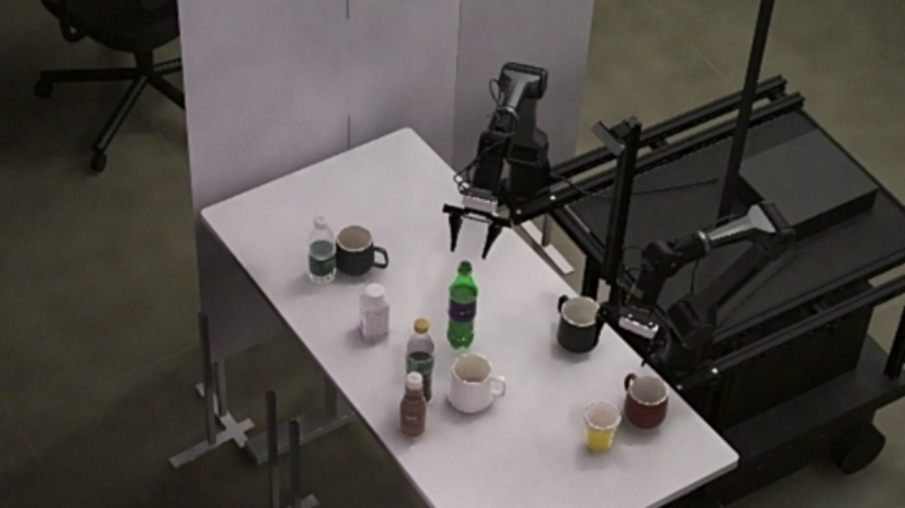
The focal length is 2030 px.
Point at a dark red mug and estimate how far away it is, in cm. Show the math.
Position in the image: (642, 413)
Edge pixels: (643, 430), (647, 374)
Apparent size = sqrt((647 - 643)^2 + (430 - 374)^2) = 56 px
Real size: about 11.6 cm
Distance from the camera = focal length * real size / apparent size = 2030 * 11.6 / 56 = 420.5 cm
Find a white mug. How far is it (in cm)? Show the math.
Position in the image: (477, 373)
Edge pixels: (453, 365), (490, 402)
Apparent size = sqrt((490 - 453)^2 + (402 - 365)^2) = 52 px
Real size: about 11.0 cm
Distance from the camera = focal length * real size / apparent size = 2030 * 11.0 / 52 = 429.4 cm
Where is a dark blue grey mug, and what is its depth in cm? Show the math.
Position in the image: (350, 251)
Edge pixels: (362, 227), (362, 275)
Apparent size = 275 - 227 = 48 px
Real size: about 10.6 cm
Distance from the camera = focal length * real size / apparent size = 2030 * 10.6 / 48 = 448.3 cm
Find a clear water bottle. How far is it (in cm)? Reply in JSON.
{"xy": [322, 240], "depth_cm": 437.0}
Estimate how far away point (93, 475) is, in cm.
511.0
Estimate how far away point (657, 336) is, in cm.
412.5
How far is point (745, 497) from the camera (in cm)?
511.6
